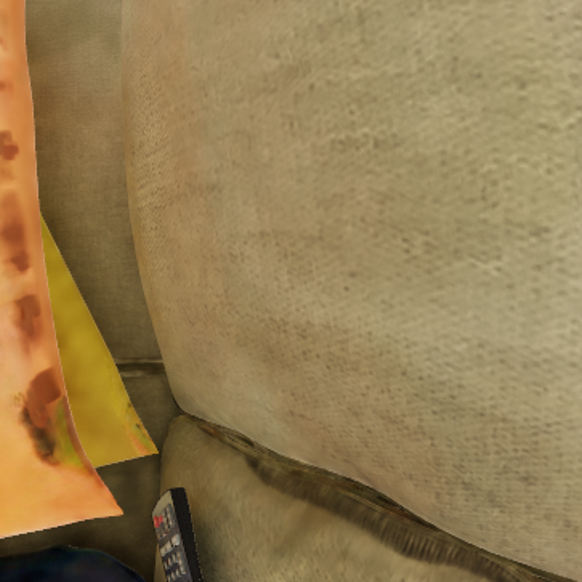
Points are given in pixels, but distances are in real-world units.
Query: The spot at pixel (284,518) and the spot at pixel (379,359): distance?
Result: 141 mm
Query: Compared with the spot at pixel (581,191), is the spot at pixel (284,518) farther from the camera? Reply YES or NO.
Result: YES
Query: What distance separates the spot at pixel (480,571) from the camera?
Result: 190 mm
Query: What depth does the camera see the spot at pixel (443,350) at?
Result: 156 mm
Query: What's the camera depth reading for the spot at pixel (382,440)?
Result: 198 mm
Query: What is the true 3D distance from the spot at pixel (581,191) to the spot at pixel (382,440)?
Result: 122 mm
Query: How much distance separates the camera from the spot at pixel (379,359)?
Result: 177 mm
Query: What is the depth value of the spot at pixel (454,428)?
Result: 164 mm
